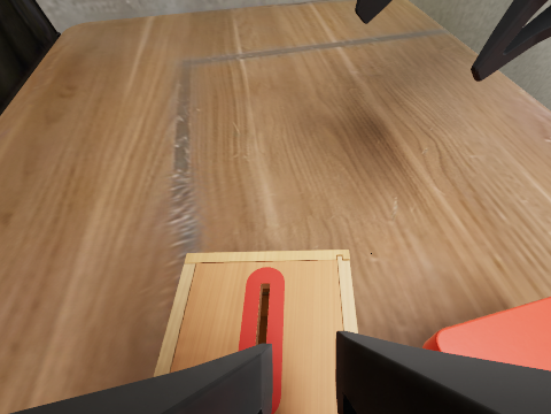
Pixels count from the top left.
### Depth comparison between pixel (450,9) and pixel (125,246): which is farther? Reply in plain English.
My answer is pixel (450,9).

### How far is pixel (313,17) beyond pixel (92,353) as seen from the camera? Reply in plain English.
The gap is 35.6 cm.

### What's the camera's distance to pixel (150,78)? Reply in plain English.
46.3 cm from the camera.

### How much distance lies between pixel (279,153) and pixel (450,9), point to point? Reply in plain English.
70.6 cm

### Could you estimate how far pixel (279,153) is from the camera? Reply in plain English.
33.3 cm from the camera.

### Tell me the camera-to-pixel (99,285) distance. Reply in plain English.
It's roughly 25.3 cm from the lens.

